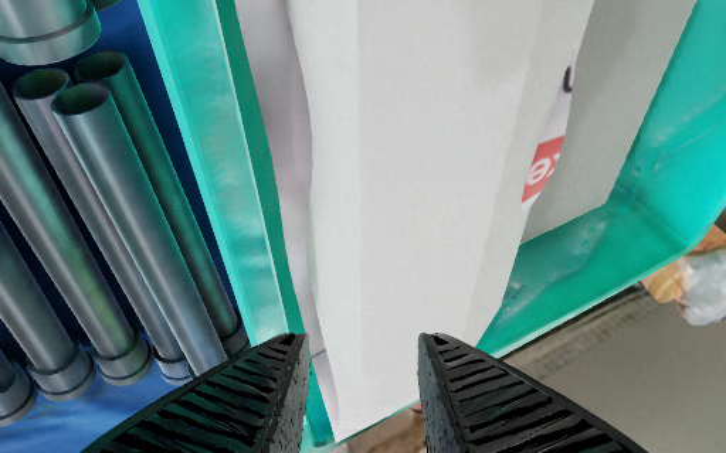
In the pointing direction, the distance still to close between the jaws and the tube seen at (148, 248) is 16 cm.
In the pointing direction, the distance still to close between the jaws and the surface at (246, 200) is 4 cm.
In the pointing direction, the distance still to close between the jaws and the surface at (392, 323) is 9 cm.
